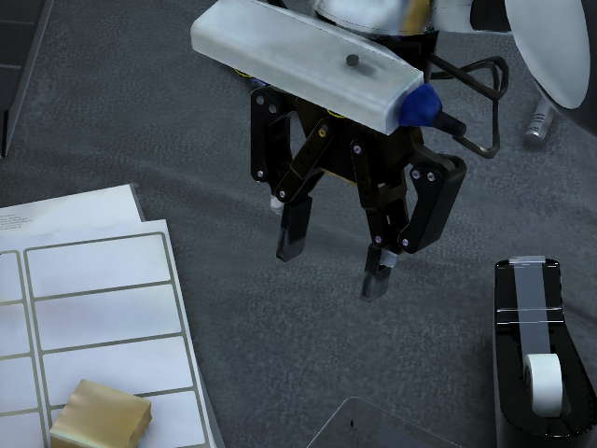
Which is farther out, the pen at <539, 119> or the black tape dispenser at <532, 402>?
The pen
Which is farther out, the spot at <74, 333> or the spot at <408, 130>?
The spot at <74, 333>
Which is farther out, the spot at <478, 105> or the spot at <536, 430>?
The spot at <478, 105>
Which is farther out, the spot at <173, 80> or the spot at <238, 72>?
The spot at <173, 80>
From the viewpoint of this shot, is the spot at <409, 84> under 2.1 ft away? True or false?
False
